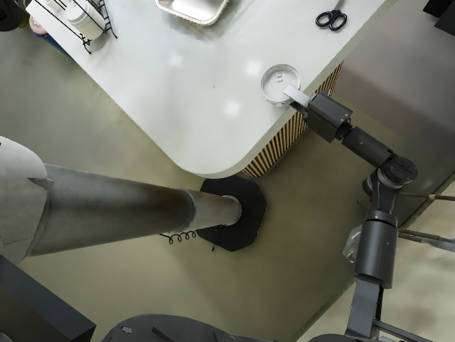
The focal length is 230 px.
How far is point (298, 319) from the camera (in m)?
1.431
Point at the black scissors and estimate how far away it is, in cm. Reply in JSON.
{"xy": [332, 15], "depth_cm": 61.0}
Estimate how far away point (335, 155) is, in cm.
153.5
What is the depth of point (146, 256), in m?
1.772
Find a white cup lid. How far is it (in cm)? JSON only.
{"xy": [281, 76], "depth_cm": 55.6}
